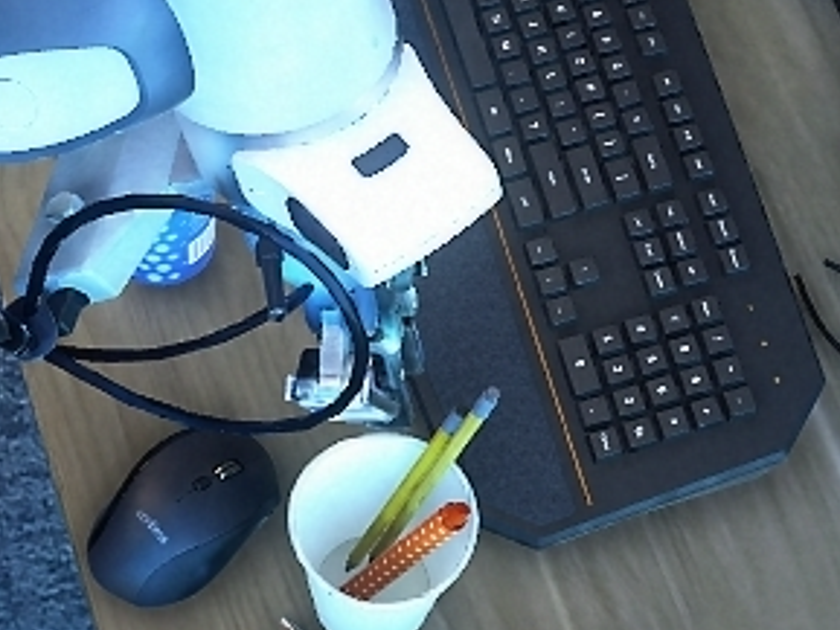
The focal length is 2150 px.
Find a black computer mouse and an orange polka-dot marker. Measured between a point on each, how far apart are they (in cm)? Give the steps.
Black computer mouse: pixel (210, 483), depth ≈ 108.2 cm
Orange polka-dot marker: pixel (443, 524), depth ≈ 101.8 cm
Difference across the image ≈ 12.5 cm
Depth difference = 108.2 - 101.8 = 6.4 cm
Straight-line distance = √(difference across the image² + depth difference²) = √(12.5² + 6.4²) = 14.0 cm
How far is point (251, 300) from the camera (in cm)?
117.6
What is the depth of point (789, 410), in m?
1.149
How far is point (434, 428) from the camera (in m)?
1.139
